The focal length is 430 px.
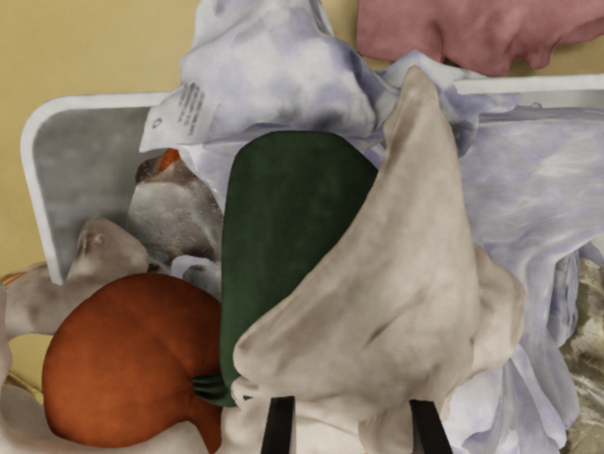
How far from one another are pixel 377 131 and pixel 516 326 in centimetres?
10.2

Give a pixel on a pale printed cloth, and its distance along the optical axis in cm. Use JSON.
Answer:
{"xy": [370, 322], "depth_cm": 12.6}

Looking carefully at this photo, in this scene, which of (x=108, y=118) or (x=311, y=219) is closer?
(x=311, y=219)

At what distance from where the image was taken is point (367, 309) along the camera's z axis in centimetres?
12.1

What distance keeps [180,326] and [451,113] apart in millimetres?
122

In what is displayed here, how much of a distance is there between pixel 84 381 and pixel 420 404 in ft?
0.34

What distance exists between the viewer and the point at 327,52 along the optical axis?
5.28 inches

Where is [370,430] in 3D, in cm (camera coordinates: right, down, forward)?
(2.1, 6.1, 13.4)

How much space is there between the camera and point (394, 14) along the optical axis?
0.26 m

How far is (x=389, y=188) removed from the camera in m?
0.11

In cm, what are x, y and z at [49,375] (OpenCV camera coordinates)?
(-8.3, 4.9, 15.3)

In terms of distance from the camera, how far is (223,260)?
13.3cm

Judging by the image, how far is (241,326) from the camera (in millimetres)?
133

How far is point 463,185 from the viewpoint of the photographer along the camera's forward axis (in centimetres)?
18.3

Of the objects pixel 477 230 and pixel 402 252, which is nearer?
pixel 402 252

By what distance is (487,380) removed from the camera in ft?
0.58

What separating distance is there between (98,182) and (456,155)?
0.559 feet

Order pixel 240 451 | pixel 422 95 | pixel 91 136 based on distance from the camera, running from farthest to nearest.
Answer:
pixel 91 136
pixel 240 451
pixel 422 95
